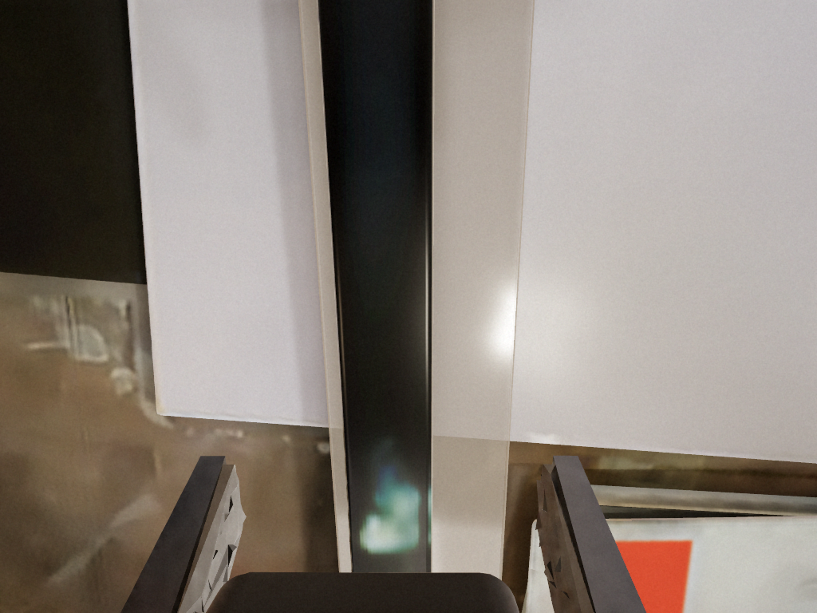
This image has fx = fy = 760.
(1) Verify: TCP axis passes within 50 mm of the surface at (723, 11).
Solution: no
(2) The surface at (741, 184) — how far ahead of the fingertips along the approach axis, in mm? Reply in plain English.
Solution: The forward offset of the surface at (741, 184) from the gripper's fingertips along the gripper's pointing direction is 92 mm.
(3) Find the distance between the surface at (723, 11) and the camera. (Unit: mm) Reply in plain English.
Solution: The picture puts the surface at (723, 11) at a depth of 188 mm.
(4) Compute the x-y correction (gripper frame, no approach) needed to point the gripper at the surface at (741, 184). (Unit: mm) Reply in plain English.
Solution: The in-plane displacement between the gripper axis and the surface at (741, 184) amounts to 94 mm right and 29 mm up.
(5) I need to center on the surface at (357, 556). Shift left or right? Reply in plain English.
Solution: With respect to the fingers, the surface at (357, 556) is located on the left.
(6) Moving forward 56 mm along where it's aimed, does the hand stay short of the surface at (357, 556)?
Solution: yes
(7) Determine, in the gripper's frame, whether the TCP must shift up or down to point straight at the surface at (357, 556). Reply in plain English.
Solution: For pointing at the surface at (357, 556), the required vertical shift in the gripper's own frame is down.
